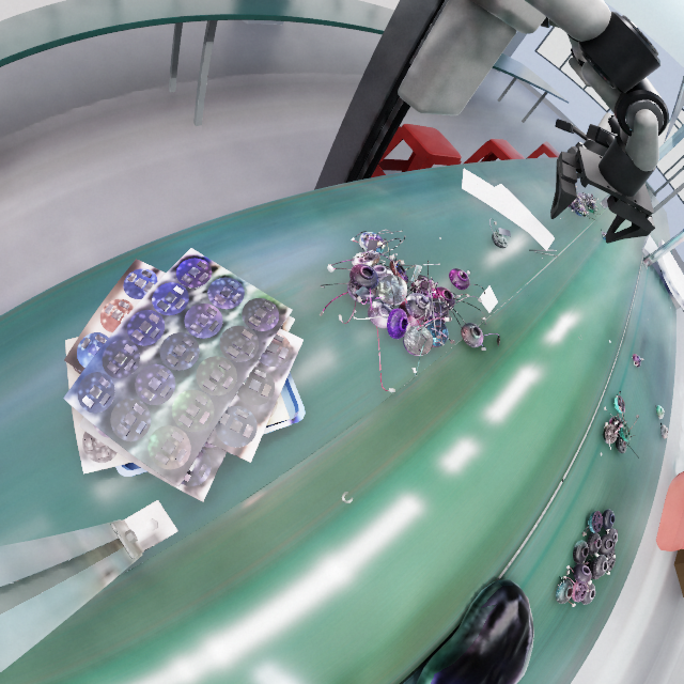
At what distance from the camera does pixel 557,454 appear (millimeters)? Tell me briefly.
I'd say 502 millimetres.
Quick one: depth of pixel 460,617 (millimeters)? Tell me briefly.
It's about 336 millimetres away.
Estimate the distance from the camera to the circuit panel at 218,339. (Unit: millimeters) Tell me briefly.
The camera is 342 millimetres from the circuit panel at 218,339.
